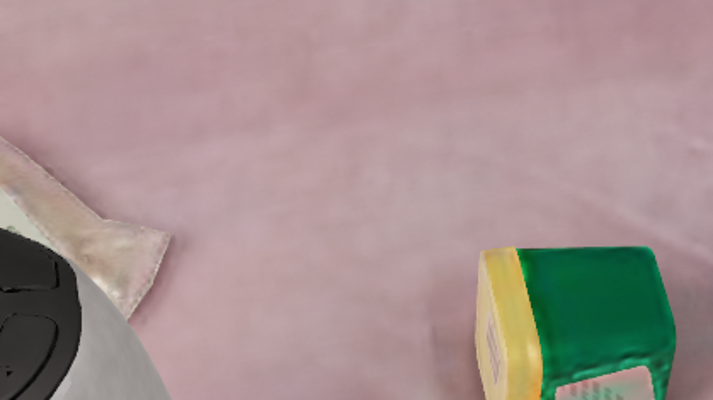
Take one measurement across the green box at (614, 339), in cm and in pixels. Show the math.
Actual size ≈ 6.0 cm
Opposite edges: (541, 347), (675, 334)
Size in pixels = √((675 − 541)² + (347 − 334)²) = 135 px
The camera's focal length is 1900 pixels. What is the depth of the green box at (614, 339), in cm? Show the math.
Depth = focal length × actual size ÷ size in pixels = 1900 × 6.0 ÷ 135 = 84.4 cm
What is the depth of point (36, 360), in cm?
37.8
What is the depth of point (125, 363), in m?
0.40
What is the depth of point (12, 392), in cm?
37.3
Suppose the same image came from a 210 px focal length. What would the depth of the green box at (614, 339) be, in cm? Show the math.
Depth = focal length × actual size ÷ size in pixels = 210 × 6.0 ÷ 135 = 9.3 cm
